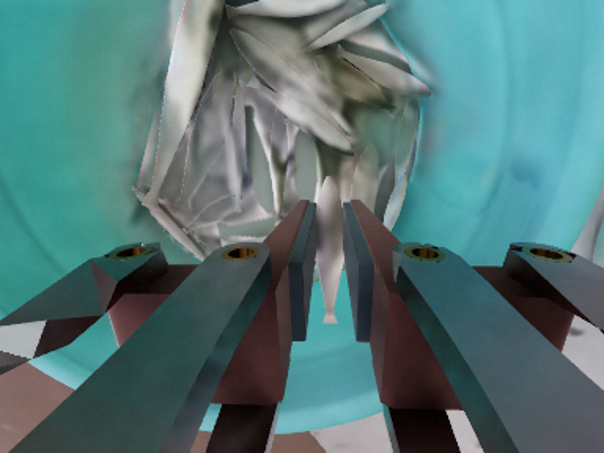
Looking at this photo, would you say the spot at (274, 216) is nearer to the camera than the small silver fish at (327, 277)?
A: Yes
B: No
B: No
i need the depth for the spot at (220, 90)
A: 33 centimeters
B: 64 centimeters
C: 17 centimeters
D: 9 centimeters
C: 17 centimeters
Which is the more distant of the spot at (560, 87) and the spot at (318, 92)?
A: the spot at (318, 92)
B: the spot at (560, 87)
A: the spot at (318, 92)
For this image, determine the depth of the spot at (175, 224).
A: 35 centimeters
B: 7 centimeters
C: 12 centimeters
D: 20 centimeters
D: 20 centimeters
Does the gap between the lens and the spot at (534, 235) exceed 7 centimeters?
A: Yes
B: No
A: Yes
